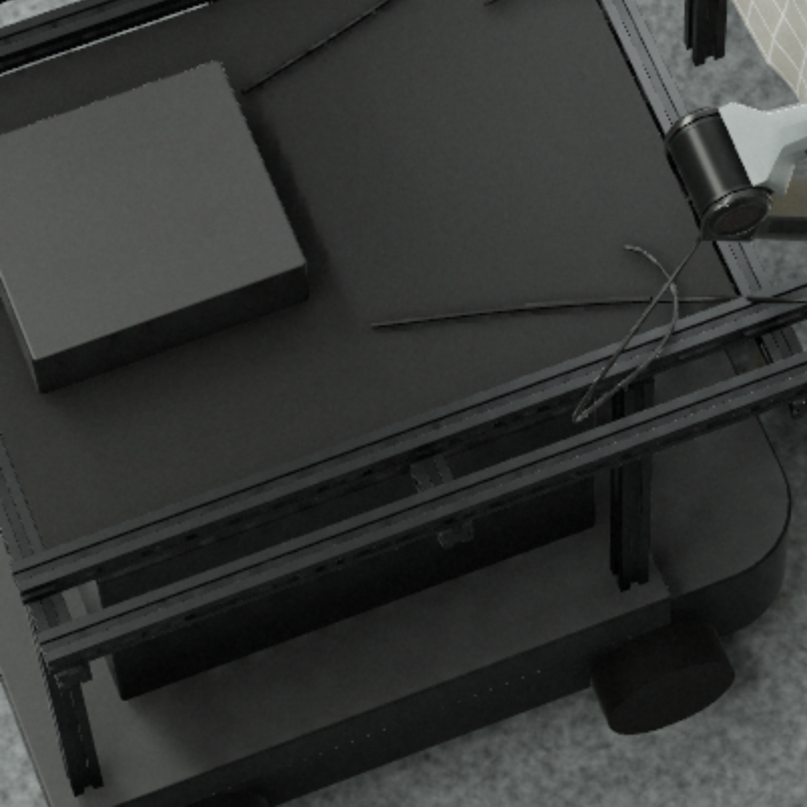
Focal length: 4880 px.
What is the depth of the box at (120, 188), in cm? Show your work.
Physical span: about 24.2 cm
Endpoints: (90, 102), (177, 347)
Apparent span = sqrt((177 - 90)^2 + (347 - 102)^2) = 260 px
Depth = focal length * physical span / apparent span = 4880 * 24.2 / 260 = 454.2 cm
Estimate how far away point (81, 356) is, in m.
4.350
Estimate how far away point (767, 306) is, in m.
4.415
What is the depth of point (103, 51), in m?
4.558
